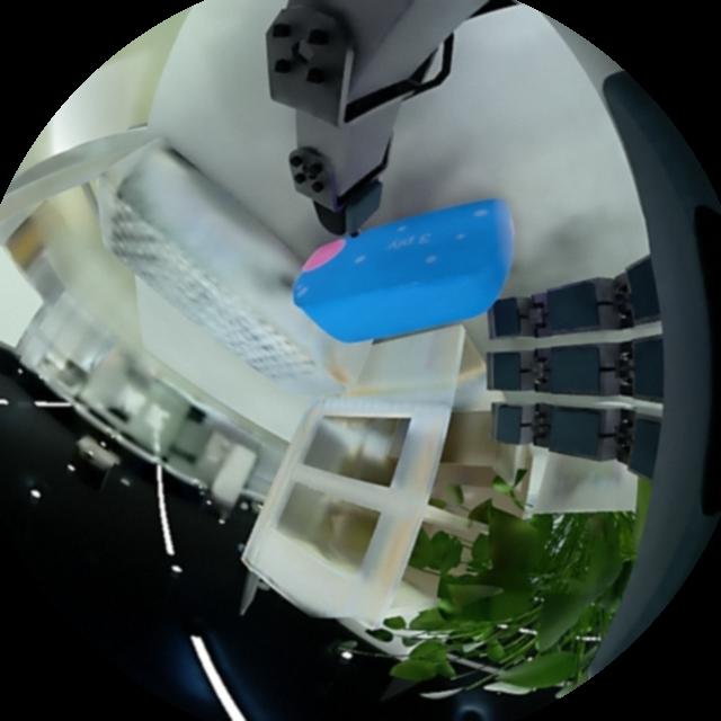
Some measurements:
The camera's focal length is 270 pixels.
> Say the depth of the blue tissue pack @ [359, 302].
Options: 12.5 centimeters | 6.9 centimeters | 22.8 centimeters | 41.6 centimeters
12.5 centimeters
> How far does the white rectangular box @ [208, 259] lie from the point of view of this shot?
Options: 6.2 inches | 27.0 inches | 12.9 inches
6.2 inches
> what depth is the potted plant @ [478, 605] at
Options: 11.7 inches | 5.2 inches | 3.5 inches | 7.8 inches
5.2 inches
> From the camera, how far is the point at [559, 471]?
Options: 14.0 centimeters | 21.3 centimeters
21.3 centimeters
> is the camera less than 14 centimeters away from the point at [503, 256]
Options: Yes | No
Yes
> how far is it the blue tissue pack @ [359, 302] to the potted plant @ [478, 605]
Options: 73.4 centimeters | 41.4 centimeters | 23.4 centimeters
23.4 centimeters
